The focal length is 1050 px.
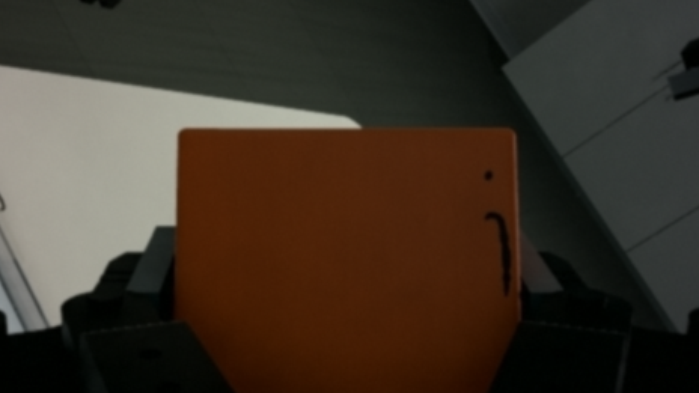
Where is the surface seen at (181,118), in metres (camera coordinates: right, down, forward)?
(-0.112, -0.052, 0.701)

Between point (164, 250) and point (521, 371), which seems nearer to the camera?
point (521, 371)

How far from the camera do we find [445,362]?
14.9 cm

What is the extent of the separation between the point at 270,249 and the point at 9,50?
1886 mm

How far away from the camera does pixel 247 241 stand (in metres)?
0.151

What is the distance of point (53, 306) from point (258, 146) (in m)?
0.367

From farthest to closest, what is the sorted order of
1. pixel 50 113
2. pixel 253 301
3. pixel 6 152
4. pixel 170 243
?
pixel 50 113, pixel 6 152, pixel 170 243, pixel 253 301

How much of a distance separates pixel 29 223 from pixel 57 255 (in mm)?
21

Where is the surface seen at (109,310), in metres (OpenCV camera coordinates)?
(-0.032, 0.015, 0.139)

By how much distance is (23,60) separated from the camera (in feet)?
6.325

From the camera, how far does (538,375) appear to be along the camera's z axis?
110mm

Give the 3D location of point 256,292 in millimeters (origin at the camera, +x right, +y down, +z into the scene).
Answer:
(-13, 14, 149)

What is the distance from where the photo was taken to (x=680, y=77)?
27.4 cm

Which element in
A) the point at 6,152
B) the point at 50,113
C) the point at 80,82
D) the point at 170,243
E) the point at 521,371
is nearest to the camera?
the point at 521,371

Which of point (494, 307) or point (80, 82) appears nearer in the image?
point (494, 307)

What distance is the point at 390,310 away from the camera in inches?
5.89

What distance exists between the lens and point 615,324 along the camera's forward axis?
0.137 metres

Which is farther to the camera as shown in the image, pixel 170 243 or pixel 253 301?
pixel 170 243

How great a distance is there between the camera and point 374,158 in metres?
0.154

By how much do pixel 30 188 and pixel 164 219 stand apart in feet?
0.328

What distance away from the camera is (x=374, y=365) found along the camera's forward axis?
0.148 m

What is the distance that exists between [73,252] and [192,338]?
428 mm
